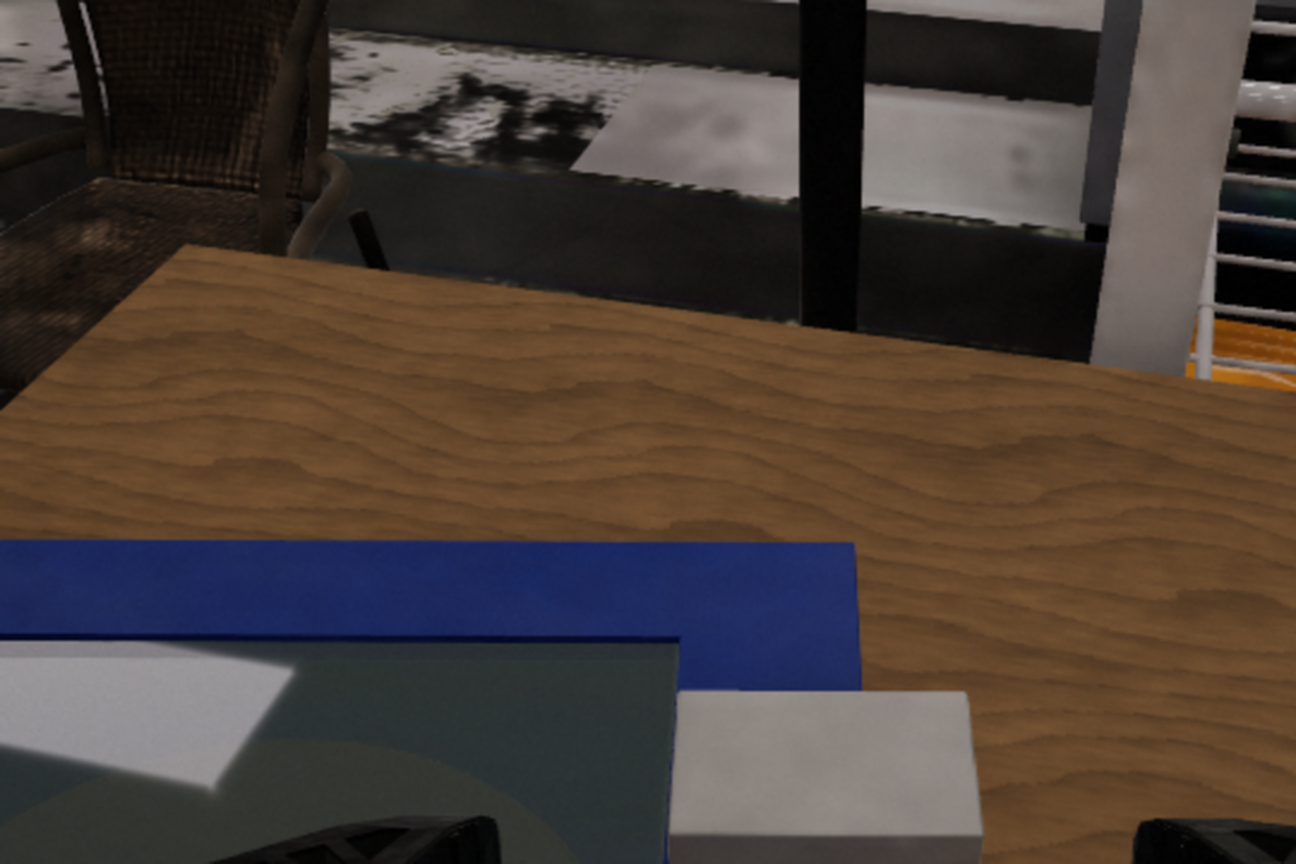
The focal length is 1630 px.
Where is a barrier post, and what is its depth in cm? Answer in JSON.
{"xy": [836, 166], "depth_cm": 152.9}
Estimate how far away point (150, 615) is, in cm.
13.8
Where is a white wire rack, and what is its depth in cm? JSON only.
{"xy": [1172, 75], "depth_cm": 23.1}
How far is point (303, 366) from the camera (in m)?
0.24
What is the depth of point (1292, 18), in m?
1.81
